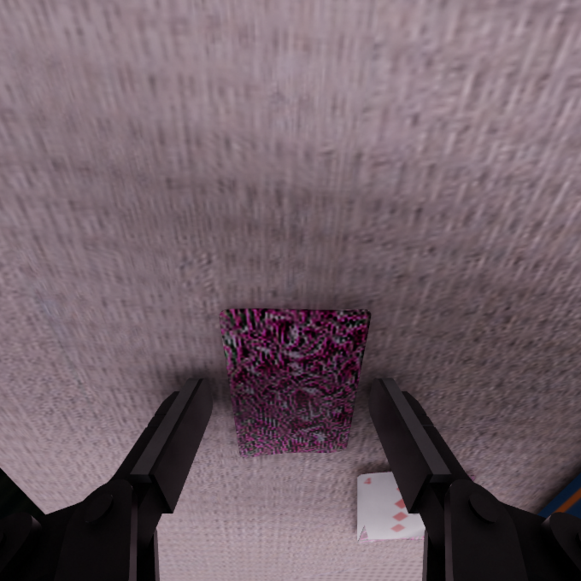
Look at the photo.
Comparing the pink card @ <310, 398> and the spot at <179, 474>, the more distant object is the pink card @ <310, 398>.
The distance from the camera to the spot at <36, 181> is 6.4 centimeters.
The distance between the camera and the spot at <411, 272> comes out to 7.4 centimeters.
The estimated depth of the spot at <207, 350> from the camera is 8.6 centimeters.
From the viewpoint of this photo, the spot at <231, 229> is 6.8 centimeters away.
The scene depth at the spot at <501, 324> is 8.1 centimeters.
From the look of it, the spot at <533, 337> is 8.3 centimeters from the camera.
